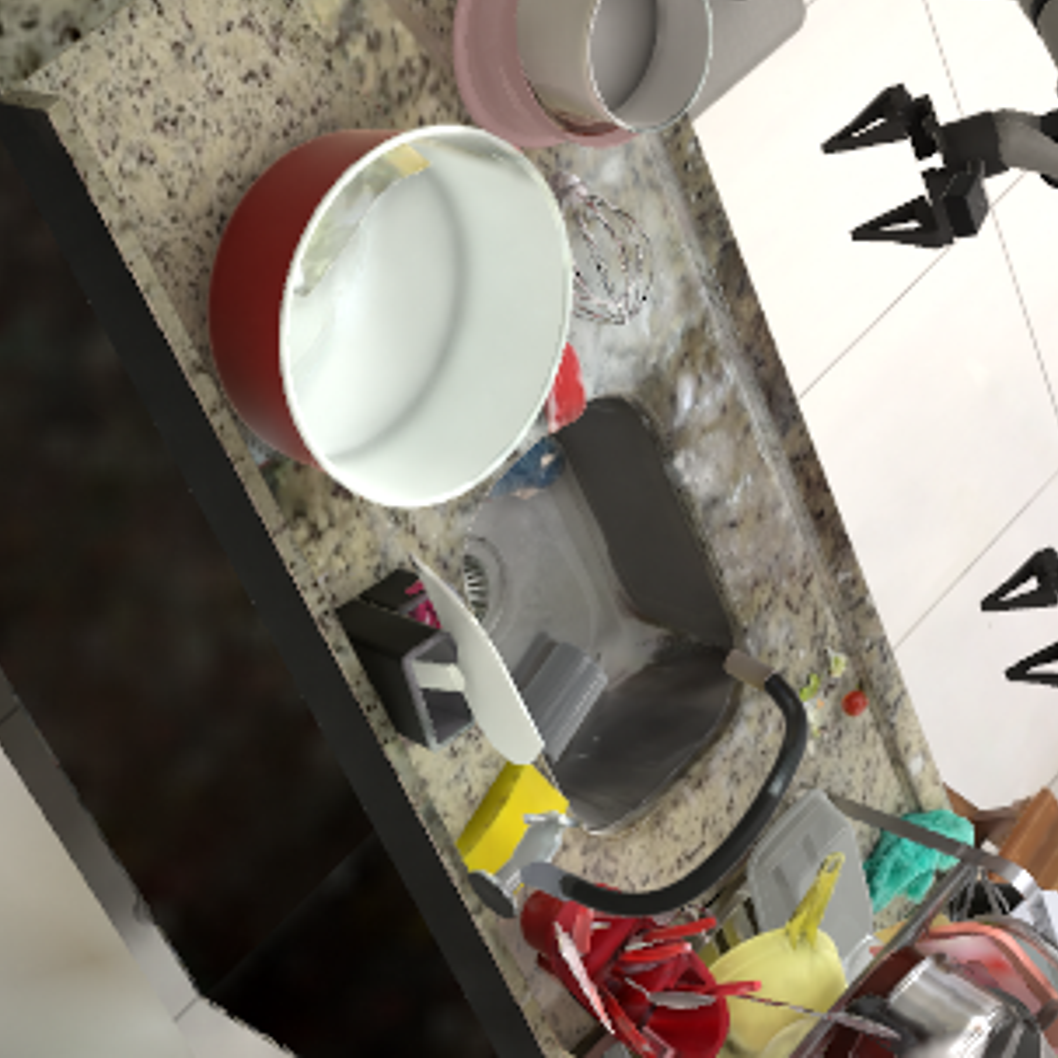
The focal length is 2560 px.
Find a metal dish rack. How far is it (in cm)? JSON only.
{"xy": [958, 874], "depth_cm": 251.3}
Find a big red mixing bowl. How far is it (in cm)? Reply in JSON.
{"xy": [319, 375], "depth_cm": 217.5}
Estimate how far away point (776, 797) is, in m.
2.18
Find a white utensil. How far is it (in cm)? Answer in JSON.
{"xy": [494, 686], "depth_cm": 213.2}
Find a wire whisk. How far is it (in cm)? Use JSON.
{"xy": [563, 186], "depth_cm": 228.4}
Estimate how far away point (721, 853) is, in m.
2.14
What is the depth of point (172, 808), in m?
3.08
